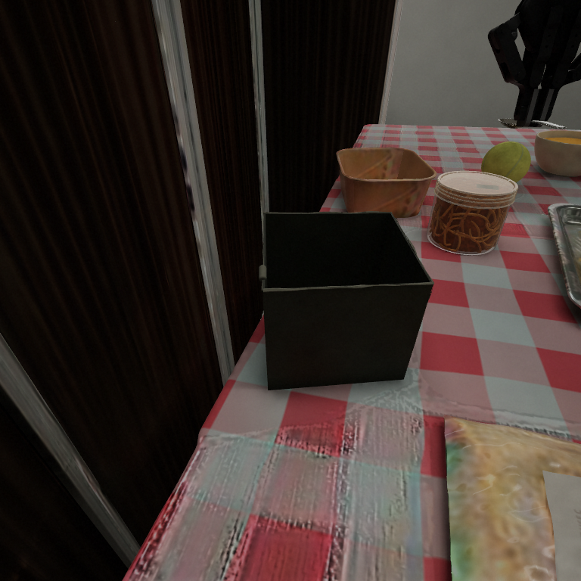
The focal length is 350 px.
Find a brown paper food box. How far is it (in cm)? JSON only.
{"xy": [390, 187], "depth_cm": 44.7}
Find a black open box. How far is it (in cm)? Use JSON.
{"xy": [365, 325], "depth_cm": 21.4}
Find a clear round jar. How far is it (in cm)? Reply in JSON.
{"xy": [467, 224], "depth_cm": 37.0}
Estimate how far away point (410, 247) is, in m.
0.234
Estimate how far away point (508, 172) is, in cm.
53.0
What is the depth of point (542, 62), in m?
0.369
